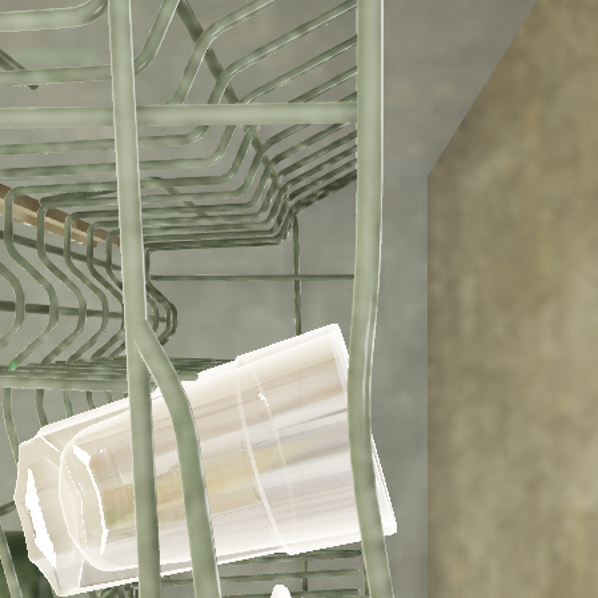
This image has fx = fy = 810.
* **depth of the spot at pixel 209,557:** 11.9 centimetres
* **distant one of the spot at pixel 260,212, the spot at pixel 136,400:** The spot at pixel 260,212
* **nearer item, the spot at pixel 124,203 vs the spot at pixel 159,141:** The spot at pixel 124,203
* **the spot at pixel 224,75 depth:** 25.0 centimetres
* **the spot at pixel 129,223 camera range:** 14.3 centimetres
